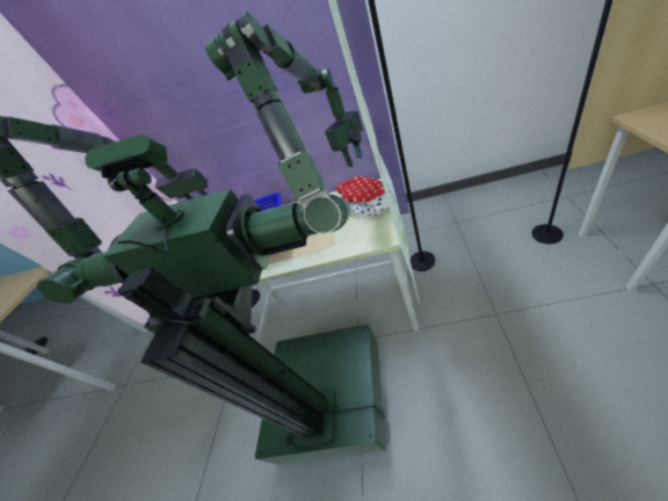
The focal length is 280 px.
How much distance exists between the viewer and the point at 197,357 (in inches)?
26.85

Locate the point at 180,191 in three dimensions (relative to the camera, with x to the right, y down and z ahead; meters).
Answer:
(-0.579, -0.229, 1.182)

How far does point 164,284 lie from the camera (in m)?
0.649

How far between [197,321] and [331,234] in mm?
633

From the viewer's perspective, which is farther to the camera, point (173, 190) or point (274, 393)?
point (173, 190)

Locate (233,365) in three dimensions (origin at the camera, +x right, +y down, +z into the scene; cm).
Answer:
(-24.9, 29.6, 76.4)

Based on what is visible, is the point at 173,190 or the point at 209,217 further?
the point at 173,190

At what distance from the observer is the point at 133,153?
2.109ft

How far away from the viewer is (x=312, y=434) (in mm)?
1118

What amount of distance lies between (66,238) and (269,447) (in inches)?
39.86

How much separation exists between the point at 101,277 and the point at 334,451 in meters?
1.015

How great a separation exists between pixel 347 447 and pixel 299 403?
278mm

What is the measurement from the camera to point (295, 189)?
61.9 centimetres

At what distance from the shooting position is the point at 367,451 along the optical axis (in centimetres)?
117.7

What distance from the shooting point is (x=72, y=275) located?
85.4cm

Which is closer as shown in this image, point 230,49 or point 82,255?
point 230,49

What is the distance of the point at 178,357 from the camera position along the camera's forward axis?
624 mm
